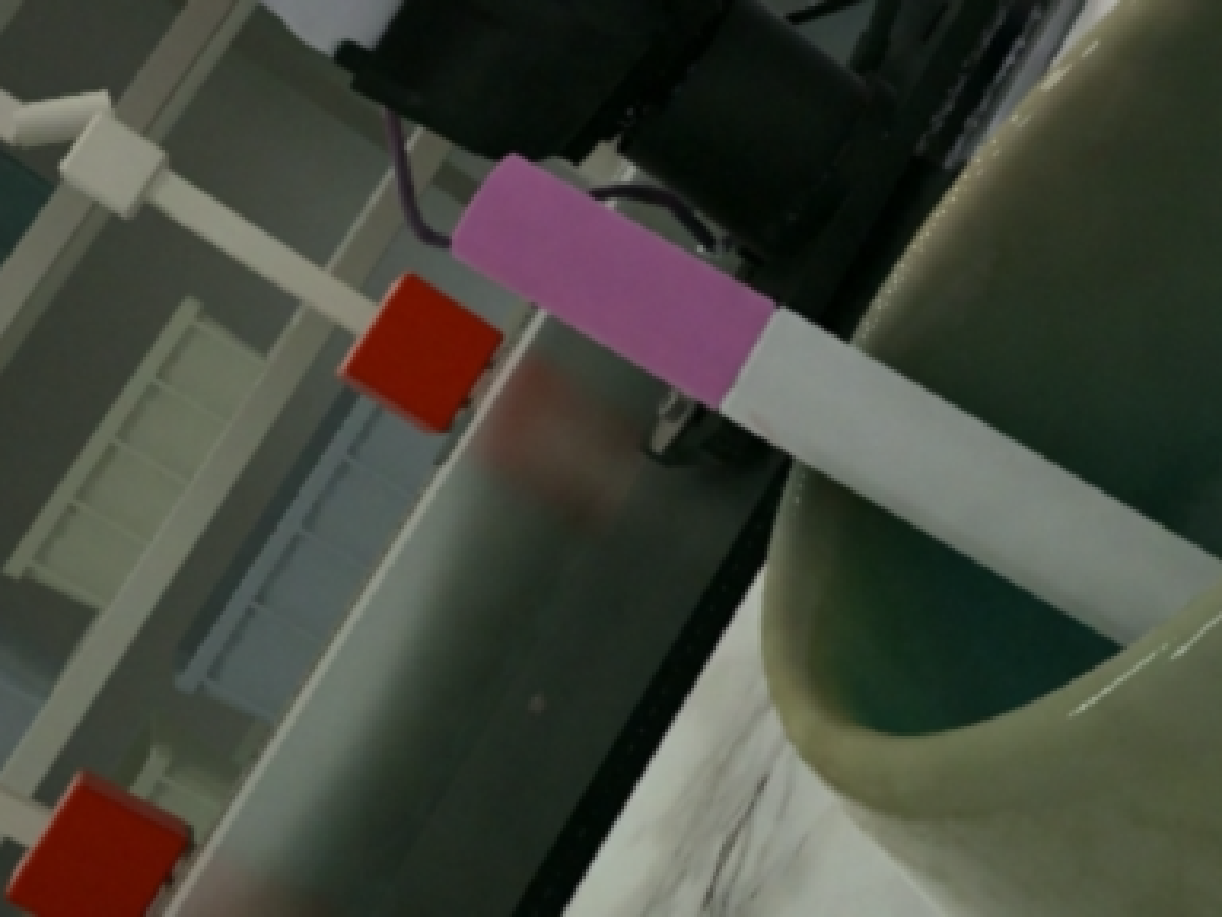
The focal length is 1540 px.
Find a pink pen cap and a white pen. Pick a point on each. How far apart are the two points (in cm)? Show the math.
Pink pen cap: pixel (564, 278), depth ≈ 14.8 cm
White pen: pixel (1051, 549), depth ≈ 14.9 cm
Difference in the image plane ≈ 5.4 cm
Depth difference = 14.9 − 14.8 = 0.1 cm
Total distance = √(difference in the image plane² + depth difference²) = √(5.4² + 0.1²) = 5.4 cm
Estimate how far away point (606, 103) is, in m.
0.46
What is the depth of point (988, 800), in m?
0.10
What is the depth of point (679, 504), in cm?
48.7
